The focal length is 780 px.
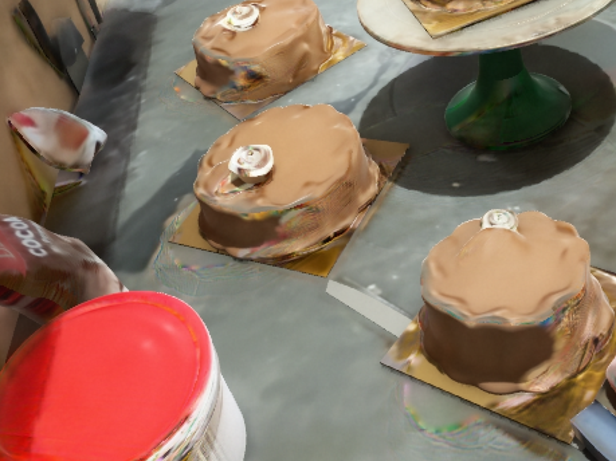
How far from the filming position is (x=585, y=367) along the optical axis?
2.043 feet

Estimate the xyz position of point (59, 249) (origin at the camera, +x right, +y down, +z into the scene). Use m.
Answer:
(-0.245, 0.019, 0.769)

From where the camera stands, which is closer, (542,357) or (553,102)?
(542,357)

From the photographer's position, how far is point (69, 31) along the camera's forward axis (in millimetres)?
1241

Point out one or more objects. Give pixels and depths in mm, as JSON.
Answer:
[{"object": "cake stand", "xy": [513, 94], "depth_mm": 845}]

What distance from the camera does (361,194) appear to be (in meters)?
0.830

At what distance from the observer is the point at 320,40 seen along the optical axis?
3.508 feet

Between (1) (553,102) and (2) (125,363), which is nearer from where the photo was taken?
(2) (125,363)

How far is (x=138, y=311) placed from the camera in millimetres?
644

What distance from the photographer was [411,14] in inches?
30.29

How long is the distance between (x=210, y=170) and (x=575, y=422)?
46.6 cm

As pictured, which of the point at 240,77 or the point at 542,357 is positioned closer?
the point at 542,357

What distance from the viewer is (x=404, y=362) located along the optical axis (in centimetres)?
67.5

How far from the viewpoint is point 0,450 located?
0.562 metres

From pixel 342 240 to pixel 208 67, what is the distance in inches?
15.25

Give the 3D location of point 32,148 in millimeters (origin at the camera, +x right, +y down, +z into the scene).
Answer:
(-354, -106, 999)

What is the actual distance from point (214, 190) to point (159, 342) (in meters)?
0.259

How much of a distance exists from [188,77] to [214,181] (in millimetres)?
362
